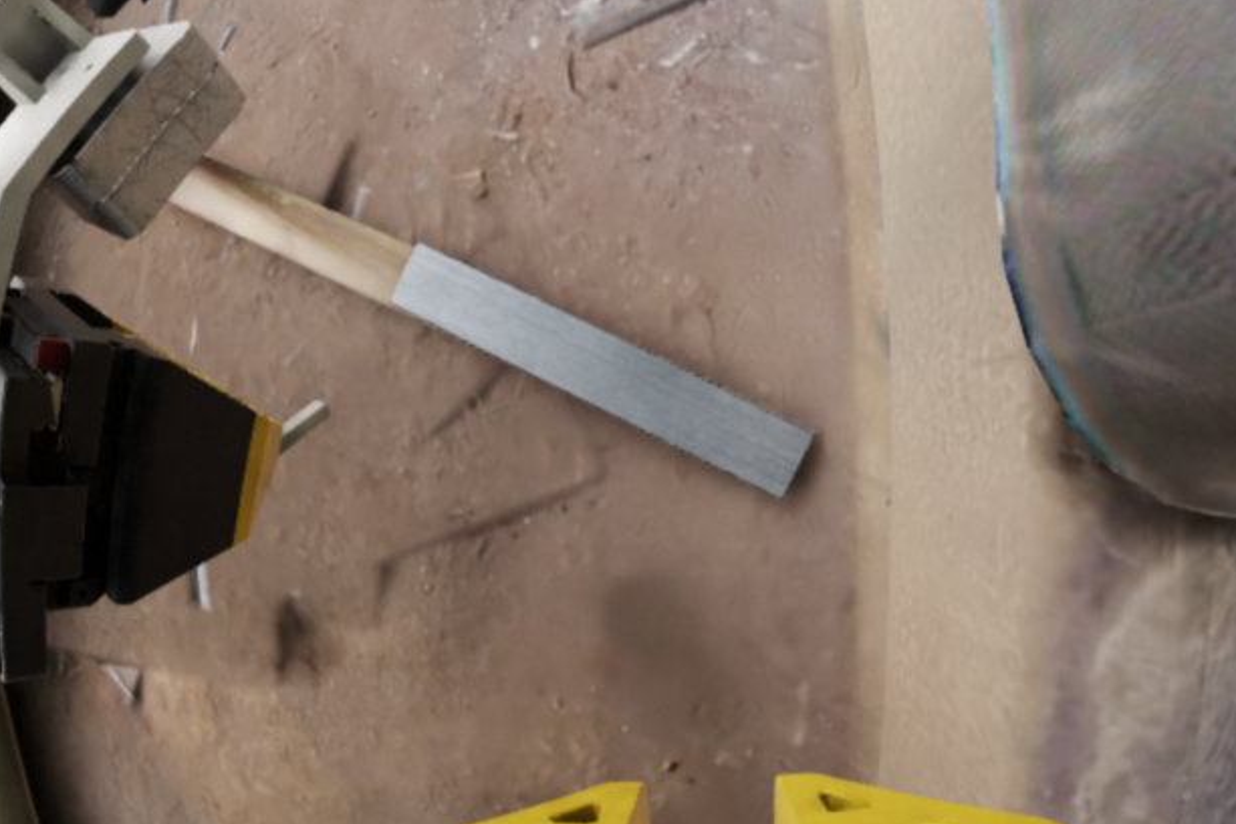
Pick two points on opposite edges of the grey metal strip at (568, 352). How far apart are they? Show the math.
Physical size ~ 15.2 cm
Endpoints: (403, 270), (798, 467)
Size in the image = sqrt((798 - 403)**2 + (467 - 270)**2) = 441 px
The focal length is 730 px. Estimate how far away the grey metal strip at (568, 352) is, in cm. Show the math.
Distance = focal length * physical size / size in the image = 730 * 15.2 / 441 = 25.2 cm
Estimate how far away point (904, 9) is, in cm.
19.2
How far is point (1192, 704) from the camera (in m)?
0.10
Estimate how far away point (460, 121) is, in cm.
24.8
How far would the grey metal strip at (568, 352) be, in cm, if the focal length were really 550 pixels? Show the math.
Distance = focal length * physical size / size in the image = 550 * 15.2 / 441 = 19.0 cm
